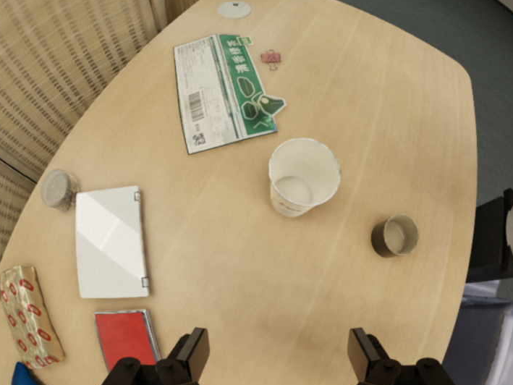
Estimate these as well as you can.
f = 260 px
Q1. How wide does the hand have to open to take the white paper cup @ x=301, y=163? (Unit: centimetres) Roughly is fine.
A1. 7

